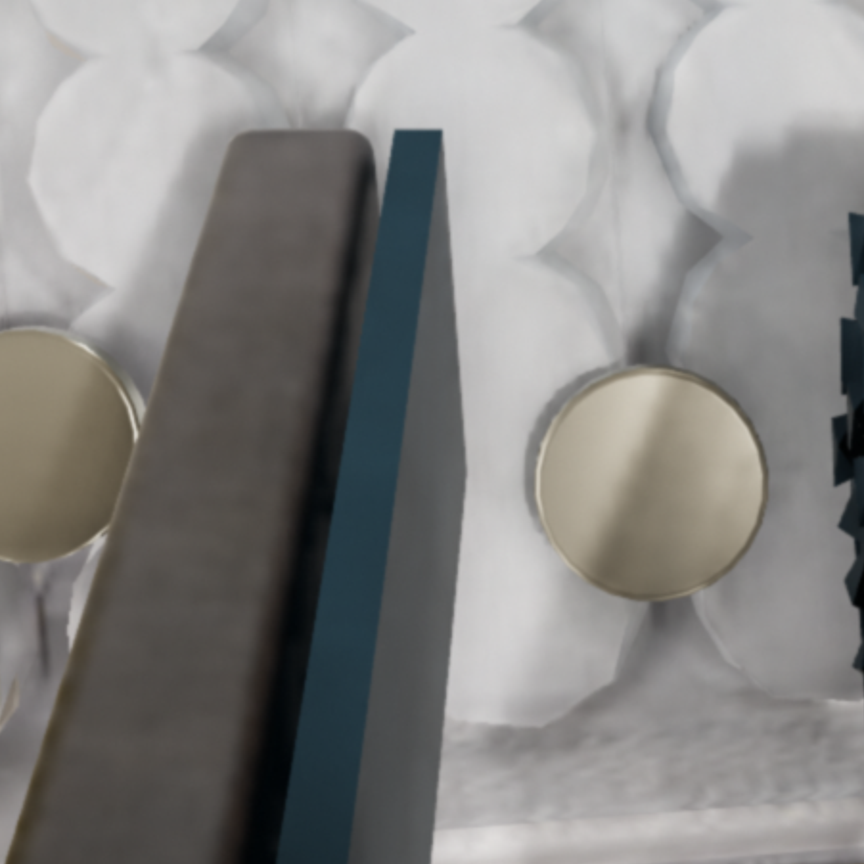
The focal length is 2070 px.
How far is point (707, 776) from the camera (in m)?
0.102
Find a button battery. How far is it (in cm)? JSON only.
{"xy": [698, 491], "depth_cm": 10.0}
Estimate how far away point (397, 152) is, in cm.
8.4
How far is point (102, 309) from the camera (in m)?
0.103
